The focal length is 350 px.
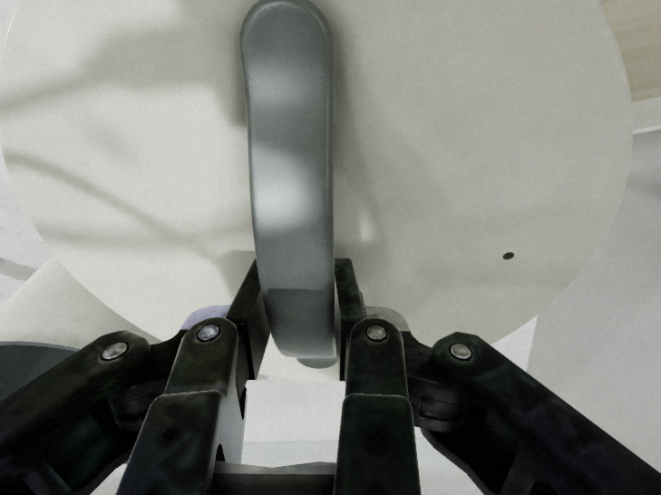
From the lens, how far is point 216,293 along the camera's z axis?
14.6 cm

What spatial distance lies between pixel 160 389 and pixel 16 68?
88 millimetres

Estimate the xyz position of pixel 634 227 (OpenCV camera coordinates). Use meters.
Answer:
(0.629, -0.042, 0.735)

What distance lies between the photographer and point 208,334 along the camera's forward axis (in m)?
0.081

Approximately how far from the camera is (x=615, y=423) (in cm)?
48.4

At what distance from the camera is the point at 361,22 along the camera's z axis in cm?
7.8

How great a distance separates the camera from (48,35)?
0.268 ft

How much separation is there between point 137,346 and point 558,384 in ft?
2.078

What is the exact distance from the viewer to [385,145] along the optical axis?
3.85 inches

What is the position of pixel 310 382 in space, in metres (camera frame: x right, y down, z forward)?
(-0.025, 0.165, 0.426)

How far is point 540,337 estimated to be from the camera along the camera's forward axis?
0.602 meters

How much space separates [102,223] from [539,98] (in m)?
0.140

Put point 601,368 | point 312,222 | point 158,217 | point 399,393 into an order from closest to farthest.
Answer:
point 399,393 → point 312,222 → point 158,217 → point 601,368

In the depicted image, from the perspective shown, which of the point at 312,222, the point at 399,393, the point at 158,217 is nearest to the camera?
the point at 399,393

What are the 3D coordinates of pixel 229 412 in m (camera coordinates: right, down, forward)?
(-0.020, 0.033, 0.070)

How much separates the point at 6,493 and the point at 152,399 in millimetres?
30

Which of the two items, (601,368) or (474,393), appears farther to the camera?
(601,368)

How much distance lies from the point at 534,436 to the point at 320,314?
5.9 centimetres

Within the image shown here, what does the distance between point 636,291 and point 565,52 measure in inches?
29.11

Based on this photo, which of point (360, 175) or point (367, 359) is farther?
point (360, 175)

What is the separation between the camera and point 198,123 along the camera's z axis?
9.5 centimetres

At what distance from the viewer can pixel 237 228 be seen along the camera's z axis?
121 mm

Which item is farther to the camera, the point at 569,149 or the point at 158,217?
the point at 158,217
